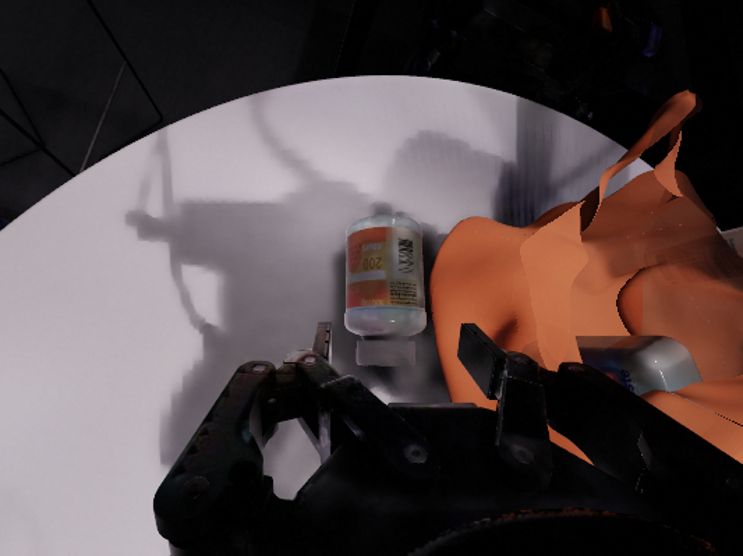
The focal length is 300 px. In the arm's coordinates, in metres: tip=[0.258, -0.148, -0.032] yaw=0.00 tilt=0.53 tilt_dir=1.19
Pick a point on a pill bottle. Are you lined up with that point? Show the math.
Pill bottle: at (378, 250)
Going straight down, the gripper lands at: (382, 334)
Offset right in the picture ≈ -0.005 m
Offset up in the picture ≈ 0.052 m
Picture right, in the arm's axes = (cos(yaw), sin(yaw)) = (cos(0.00), sin(0.00)) = (1.000, 0.000)
Picture up, in the arm's axes = (-sin(yaw), cos(yaw)) = (0.000, 1.000)
Move = offset right * picture right + offset up * picture up = -0.005 * (1.000, 0.000) + 0.052 * (0.000, 1.000) = (-0.005, 0.052) m
Goal = tip + move = (0.258, -0.148) + (-0.005, 0.052) = (0.253, -0.096) m
Length of the move = sqrt((-0.005)^2 + 0.052^2) = 0.052 m
Lined up (within 0.02 m)? 0.052 >= 0.02, so no
